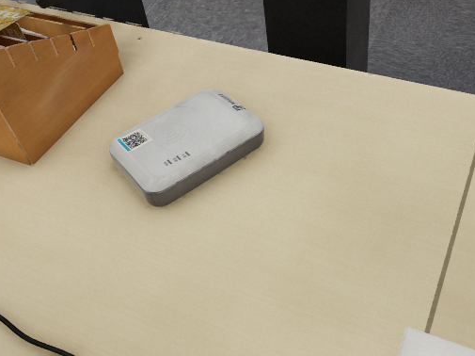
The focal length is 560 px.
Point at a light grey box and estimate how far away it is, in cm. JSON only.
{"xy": [212, 139], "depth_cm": 49.9}
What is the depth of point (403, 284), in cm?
40.9
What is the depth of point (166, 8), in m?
2.182
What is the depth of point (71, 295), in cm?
42.4
